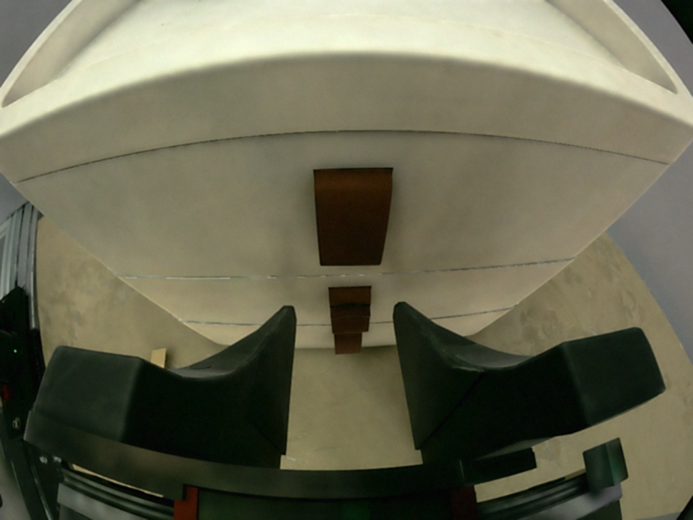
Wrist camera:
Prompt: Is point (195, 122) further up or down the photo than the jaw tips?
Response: Point (195, 122) is further up in the photo.

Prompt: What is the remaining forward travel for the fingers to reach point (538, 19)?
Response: Looks like 5.4 centimetres.

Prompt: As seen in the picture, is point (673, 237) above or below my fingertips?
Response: In the picture, point (673, 237) is above the fingertips.

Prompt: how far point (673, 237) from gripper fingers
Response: It's 43.1 centimetres.

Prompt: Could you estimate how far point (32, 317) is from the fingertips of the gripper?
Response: roughly 43.3 centimetres

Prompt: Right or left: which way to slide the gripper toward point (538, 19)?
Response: Looks like right.

